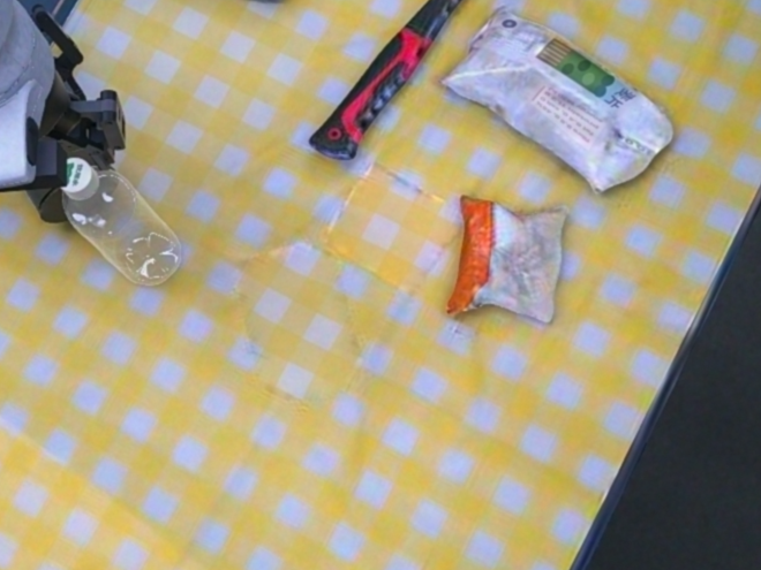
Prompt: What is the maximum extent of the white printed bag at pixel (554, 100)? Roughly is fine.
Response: Around 21cm

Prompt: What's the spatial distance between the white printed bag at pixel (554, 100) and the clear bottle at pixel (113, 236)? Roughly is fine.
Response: Around 43cm

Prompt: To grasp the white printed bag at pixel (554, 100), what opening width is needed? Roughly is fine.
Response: Around 10cm

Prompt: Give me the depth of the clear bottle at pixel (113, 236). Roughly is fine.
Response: Around 129cm

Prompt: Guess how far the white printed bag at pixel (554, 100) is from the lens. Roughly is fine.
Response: Around 142cm

